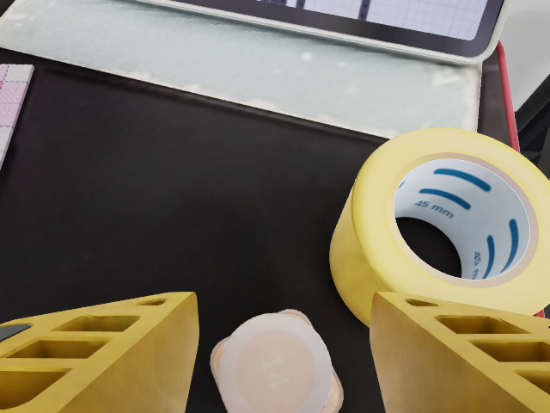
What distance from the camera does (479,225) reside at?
15.3 cm

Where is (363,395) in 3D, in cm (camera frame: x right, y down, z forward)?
(3.3, 6.9, 15.0)

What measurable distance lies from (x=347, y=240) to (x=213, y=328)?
6.5cm

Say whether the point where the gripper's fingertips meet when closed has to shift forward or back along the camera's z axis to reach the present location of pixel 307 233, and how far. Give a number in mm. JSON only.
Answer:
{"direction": "forward", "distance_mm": 81}

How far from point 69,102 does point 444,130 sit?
0.571ft

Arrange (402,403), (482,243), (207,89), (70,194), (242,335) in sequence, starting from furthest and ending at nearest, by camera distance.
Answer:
1. (207,89)
2. (70,194)
3. (482,243)
4. (242,335)
5. (402,403)

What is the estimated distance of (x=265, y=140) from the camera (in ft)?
0.642

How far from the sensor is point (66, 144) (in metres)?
0.193

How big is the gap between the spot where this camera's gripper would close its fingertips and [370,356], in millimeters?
77

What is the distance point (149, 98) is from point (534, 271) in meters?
0.178

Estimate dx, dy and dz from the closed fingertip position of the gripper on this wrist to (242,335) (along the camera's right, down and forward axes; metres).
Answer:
(-0.010, 0.008, 0.008)

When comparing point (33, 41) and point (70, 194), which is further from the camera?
point (33, 41)

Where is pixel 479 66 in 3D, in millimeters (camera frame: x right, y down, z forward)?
(107, -73, 213)

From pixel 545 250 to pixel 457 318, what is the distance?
7.1 cm

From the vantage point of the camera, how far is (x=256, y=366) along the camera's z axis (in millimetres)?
100

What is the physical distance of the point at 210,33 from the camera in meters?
0.219

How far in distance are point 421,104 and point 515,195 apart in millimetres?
84

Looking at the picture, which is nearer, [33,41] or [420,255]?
[420,255]

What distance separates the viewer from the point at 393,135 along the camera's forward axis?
0.193 meters

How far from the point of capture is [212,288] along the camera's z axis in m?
0.165

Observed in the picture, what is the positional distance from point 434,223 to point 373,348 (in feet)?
0.318

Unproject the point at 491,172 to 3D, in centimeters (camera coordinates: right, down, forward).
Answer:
(7.1, -1.1, 13.4)

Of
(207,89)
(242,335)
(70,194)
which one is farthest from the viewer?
(207,89)

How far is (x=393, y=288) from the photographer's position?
0.382ft

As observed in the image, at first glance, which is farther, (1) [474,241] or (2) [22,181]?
(2) [22,181]

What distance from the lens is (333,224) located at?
0.585 feet

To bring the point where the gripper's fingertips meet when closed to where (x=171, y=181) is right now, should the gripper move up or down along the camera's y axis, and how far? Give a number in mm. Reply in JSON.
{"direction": "up", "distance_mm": 36}
